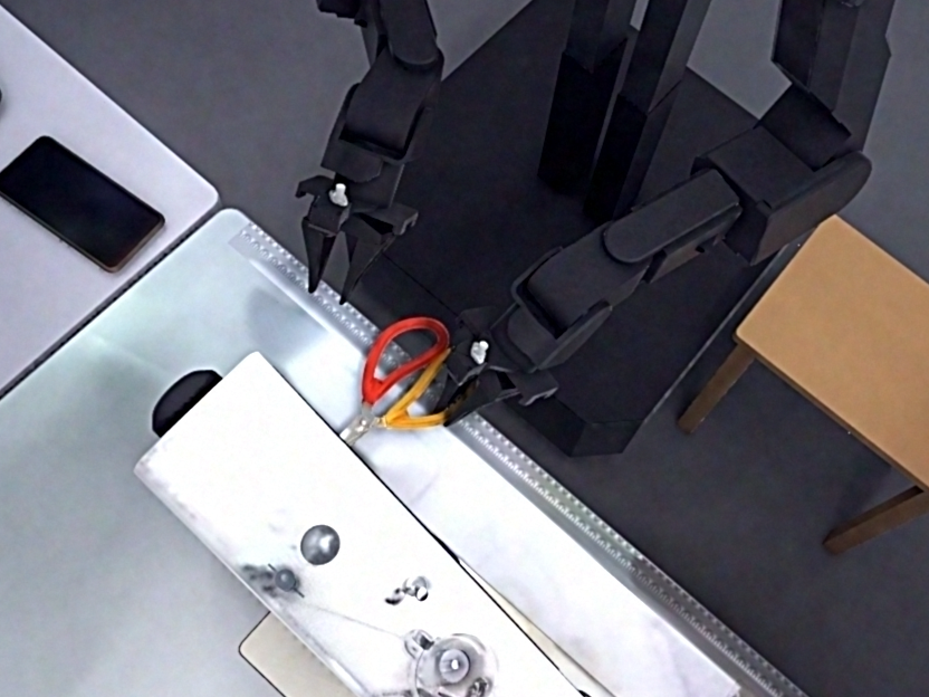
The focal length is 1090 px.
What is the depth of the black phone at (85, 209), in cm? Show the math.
Real span ≈ 16.5 cm
Edges: (14, 158), (141, 248)
Span in the image = sqrt((141 - 14)^2 + (248 - 158)^2) = 156 px
Depth = focal length * real span / span in the image = 1090 * 16.5 / 156 = 115.3 cm
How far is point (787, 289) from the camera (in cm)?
150.0
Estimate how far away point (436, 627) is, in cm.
76.0
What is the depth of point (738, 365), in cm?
153.5
